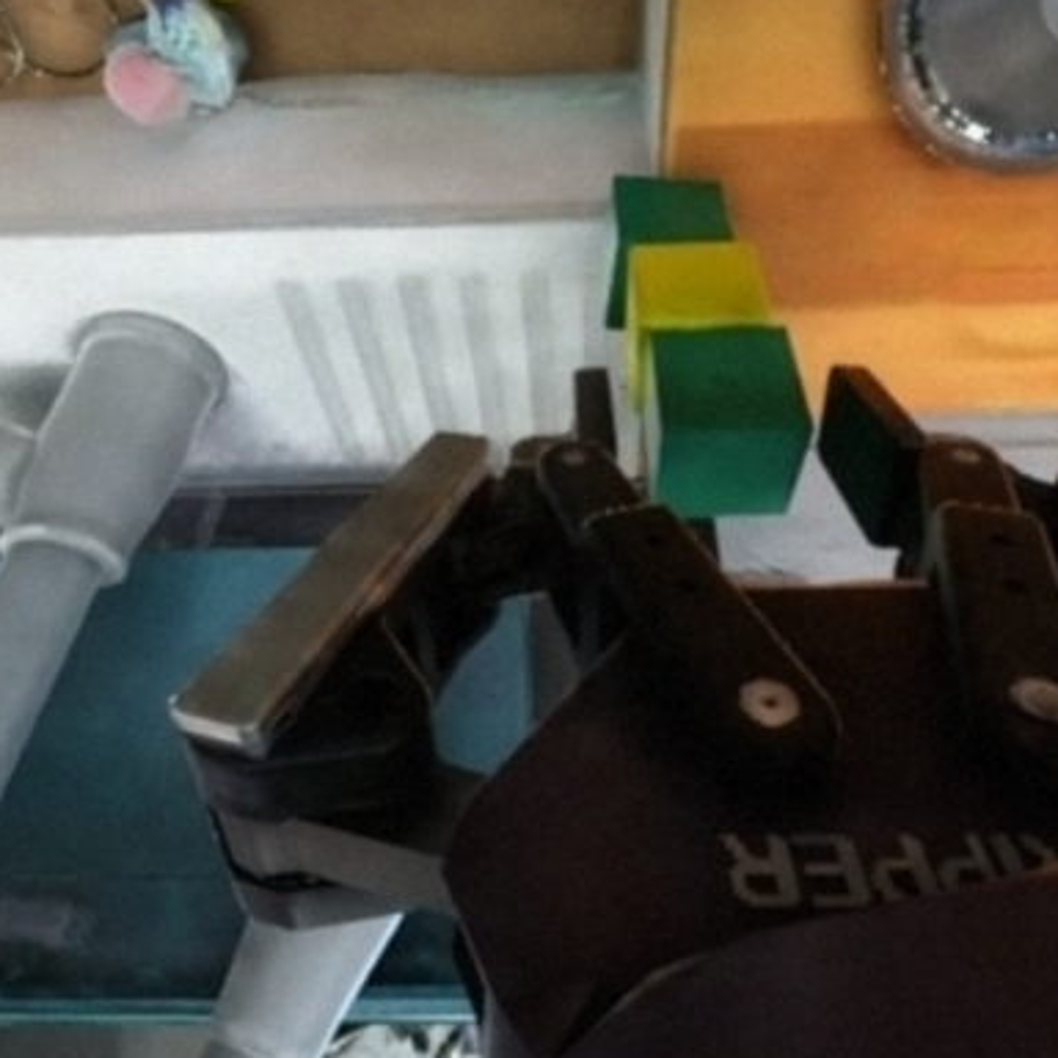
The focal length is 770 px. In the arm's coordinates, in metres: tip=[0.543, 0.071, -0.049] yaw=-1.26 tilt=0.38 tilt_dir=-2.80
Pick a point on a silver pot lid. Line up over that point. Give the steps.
Silver pot lid: pixel (1048, 1)
Where the gripper would land: (709, 366)
Error right in the image ≈ 0.072 m
Error up in the image ≈ 0.055 m
Image right, in the arm's axes = (cos(yaw), sin(yaw)) = (cos(-1.26), sin(-1.26)) = (0.306, -0.952)
Image up, in the arm's axes = (-sin(yaw), cos(yaw)) = (0.952, 0.306)
Move = error right · image right + error up · image up = 0.072 · (0.306, -0.952) + 0.055 · (0.952, 0.306) = (0.074, -0.052) m
New position = tip + move = (0.543, 0.071) + (0.074, -0.052) = (0.617, 0.019) m
Length of the move = √(0.074² + (-0.052)²) = 0.090 m
Already lined up (within 0.02 m)? 0.090 ≥ 0.02, so no
